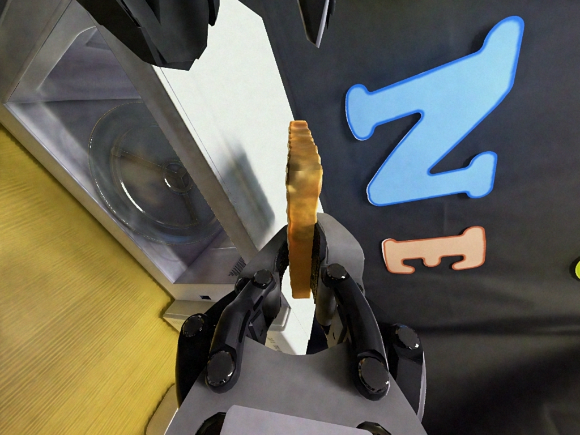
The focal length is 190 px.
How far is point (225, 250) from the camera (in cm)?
34.0
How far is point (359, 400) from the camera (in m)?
0.052
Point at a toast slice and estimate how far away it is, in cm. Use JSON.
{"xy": [300, 153], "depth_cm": 8.5}
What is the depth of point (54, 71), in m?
0.205
